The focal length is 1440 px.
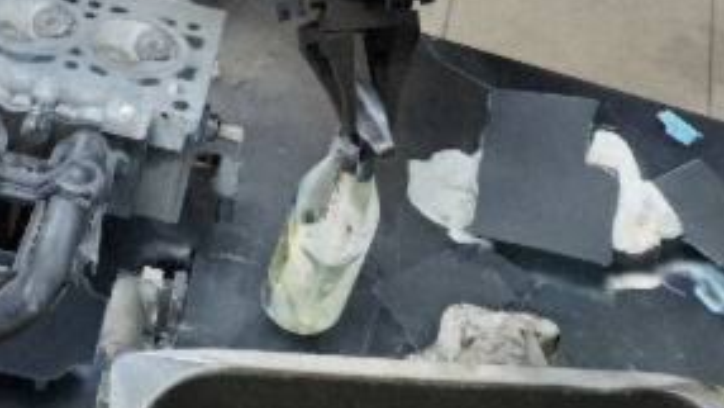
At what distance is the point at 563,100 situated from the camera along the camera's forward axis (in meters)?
1.463

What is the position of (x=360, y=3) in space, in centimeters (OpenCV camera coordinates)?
(-0.1, -14.0, 100.6)

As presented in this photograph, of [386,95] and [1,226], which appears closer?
[386,95]

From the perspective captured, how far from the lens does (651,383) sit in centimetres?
112.5

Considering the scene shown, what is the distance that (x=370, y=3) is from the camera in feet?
3.312

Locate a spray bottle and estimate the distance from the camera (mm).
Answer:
(307, 305), 1169 mm

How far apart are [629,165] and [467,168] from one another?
0.163 meters

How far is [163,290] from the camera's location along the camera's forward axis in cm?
113.1

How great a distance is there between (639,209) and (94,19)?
0.539 meters

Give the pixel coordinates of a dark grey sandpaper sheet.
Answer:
(560,198)

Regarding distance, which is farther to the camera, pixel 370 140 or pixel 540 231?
pixel 540 231

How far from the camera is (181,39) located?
1181 millimetres

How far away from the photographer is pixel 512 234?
1.316 meters

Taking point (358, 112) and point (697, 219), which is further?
point (697, 219)

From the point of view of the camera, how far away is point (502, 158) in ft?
4.633

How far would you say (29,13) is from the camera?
1167 millimetres

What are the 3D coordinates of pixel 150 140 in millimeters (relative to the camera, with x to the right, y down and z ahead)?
(-164, -49, 1113)

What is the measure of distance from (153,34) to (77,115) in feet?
0.389

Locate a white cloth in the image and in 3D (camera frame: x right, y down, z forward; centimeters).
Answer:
(656,224), at (27.5, 1.9, 135.9)

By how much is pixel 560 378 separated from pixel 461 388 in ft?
0.257
